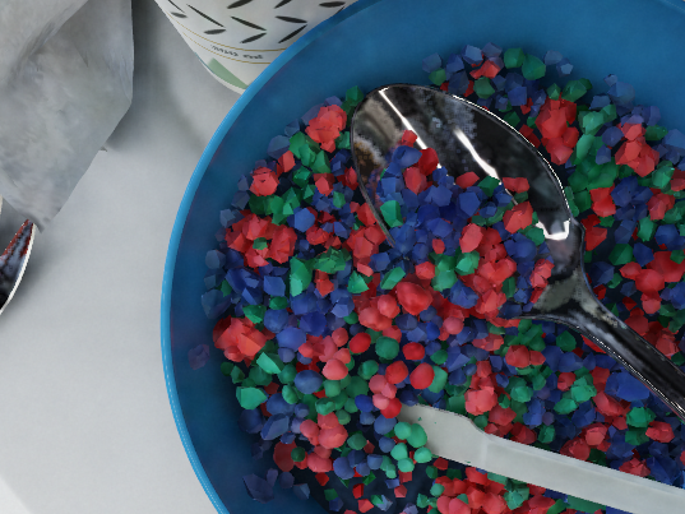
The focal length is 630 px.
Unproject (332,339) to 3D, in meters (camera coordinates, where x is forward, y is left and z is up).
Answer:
(0.182, 0.004, -0.026)

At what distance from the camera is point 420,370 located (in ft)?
0.589

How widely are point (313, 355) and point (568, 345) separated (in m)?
0.079

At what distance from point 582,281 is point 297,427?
0.293 feet

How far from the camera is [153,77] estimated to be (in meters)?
0.228

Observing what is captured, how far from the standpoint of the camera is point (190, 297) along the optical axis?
16.5 cm

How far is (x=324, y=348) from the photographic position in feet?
0.595

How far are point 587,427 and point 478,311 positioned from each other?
0.165 feet

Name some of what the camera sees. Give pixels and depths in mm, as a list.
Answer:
- blue bowl (564, 4): 178 mm

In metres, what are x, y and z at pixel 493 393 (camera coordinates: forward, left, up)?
(0.182, -0.043, -0.041)

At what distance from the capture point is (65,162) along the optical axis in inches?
6.85

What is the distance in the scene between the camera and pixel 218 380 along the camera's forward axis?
0.567 feet

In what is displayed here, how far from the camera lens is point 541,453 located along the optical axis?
0.169m

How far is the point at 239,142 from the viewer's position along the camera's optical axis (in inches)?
6.61
